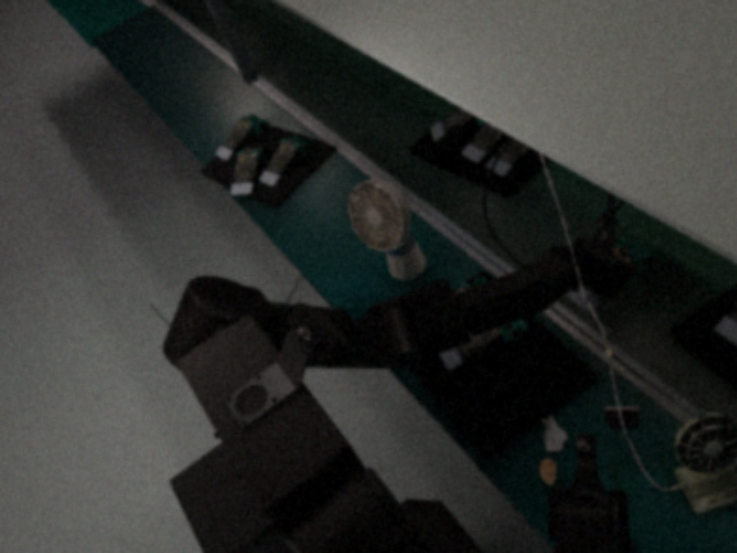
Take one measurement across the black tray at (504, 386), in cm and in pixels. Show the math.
Real size ≈ 25.5 cm
Edge pixels: (447, 413), (556, 338)
Size in the image = √((556 - 447)² + (413 - 338)²) = 132 px
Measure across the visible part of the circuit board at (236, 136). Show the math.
Real size ≈ 16.6 cm
Edge pixels: (216, 152), (261, 118)
Size in the image = √((261 - 216)² + (152 - 118)²) = 56 px
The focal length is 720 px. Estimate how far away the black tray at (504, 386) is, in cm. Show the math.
Distance = focal length · real size / size in the image = 720 · 25.5 / 132 = 139.1 cm
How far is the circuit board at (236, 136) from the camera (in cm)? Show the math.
Distance = focal length · real size / size in the image = 720 · 16.6 / 56 = 213.4 cm
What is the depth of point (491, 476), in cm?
124.3
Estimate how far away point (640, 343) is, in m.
1.335
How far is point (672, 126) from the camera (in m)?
0.927
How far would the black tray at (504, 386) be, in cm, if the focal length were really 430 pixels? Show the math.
Distance = focal length · real size / size in the image = 430 · 25.5 / 132 = 83.1 cm
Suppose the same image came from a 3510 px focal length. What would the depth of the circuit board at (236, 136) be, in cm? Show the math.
Distance = focal length · real size / size in the image = 3510 · 16.6 / 56 = 1040.5 cm
